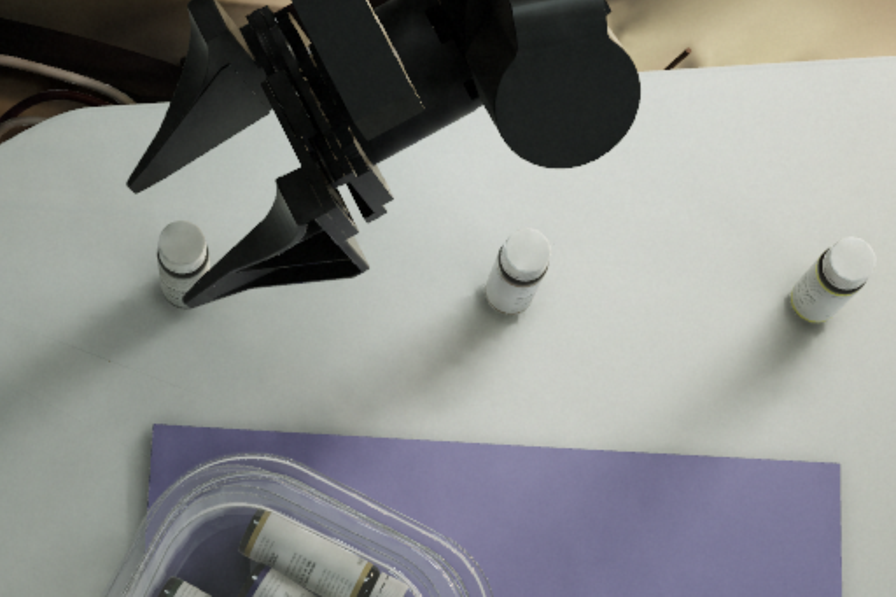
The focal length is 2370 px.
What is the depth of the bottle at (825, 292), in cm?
109.0
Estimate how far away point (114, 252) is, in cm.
114.0
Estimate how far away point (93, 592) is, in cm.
109.9
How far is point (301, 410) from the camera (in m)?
1.124
